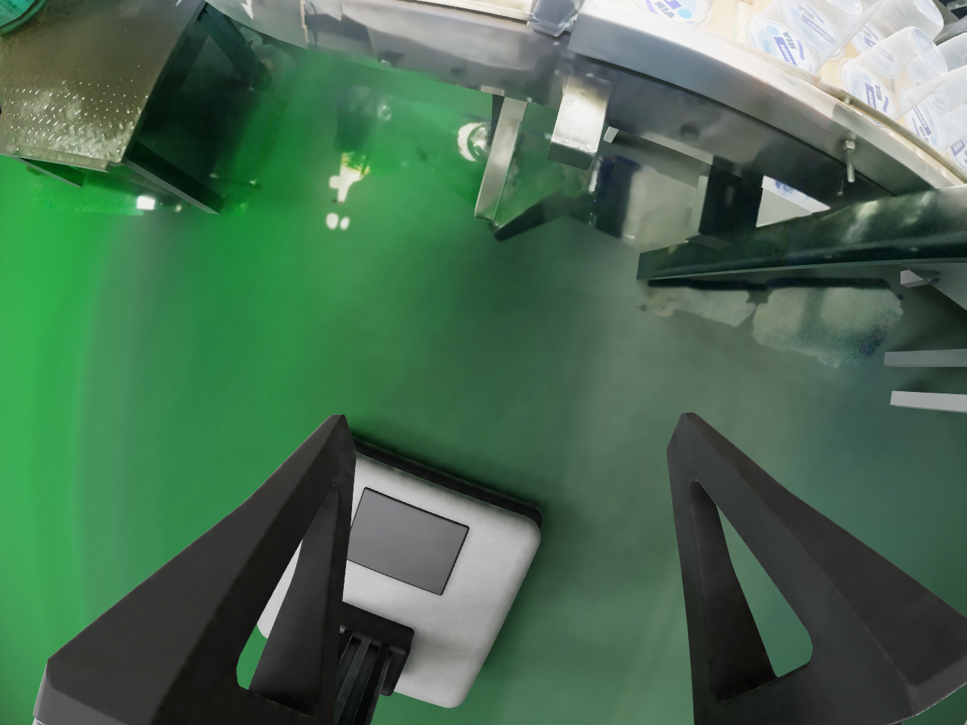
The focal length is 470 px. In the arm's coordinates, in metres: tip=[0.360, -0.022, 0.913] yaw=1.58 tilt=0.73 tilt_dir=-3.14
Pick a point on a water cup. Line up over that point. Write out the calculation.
Water cup: pixel (890, 87)
Spot straight below the gripper: (483, 374)
Offset right in the image ~ 0.277 m
Offset up in the image ~ 0.209 m
Image right, in the arm's axes = (cos(yaw), sin(yaw)) = (cos(1.58), sin(1.58)) = (-0.009, 1.000)
Image up, in the arm's axes = (-sin(yaw), cos(yaw)) = (-1.000, -0.009)
Move = offset right * image right + offset up * image up = 0.277 * (-0.009, 1.000) + 0.209 * (-1.000, -0.009) = (-0.211, 0.275) m
Goal = tip + move = (0.360, -0.022) + (-0.211, 0.275) = (0.149, 0.253) m
Distance to move = sqrt((-0.211)**2 + 0.275**2) = 0.347 m
Lined up to begin with (within 0.02 m)? 0.347 >= 0.02, so no
